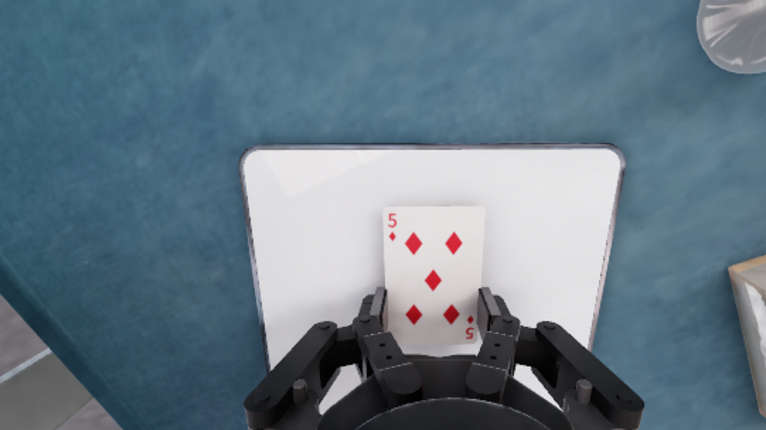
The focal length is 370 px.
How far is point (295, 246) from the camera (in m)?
0.227
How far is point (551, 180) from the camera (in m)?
0.213
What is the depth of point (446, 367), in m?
0.144
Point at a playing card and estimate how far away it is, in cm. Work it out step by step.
Location: (433, 245)
Opposite edges: (385, 276), (481, 274)
Size in the image = √((481 − 385)² + (276 − 274)²) = 96 px
Actual size ≈ 5.4 cm
Distance = focal length × actual size / size in the image = 370 × 5.4 / 96 = 20.8 cm
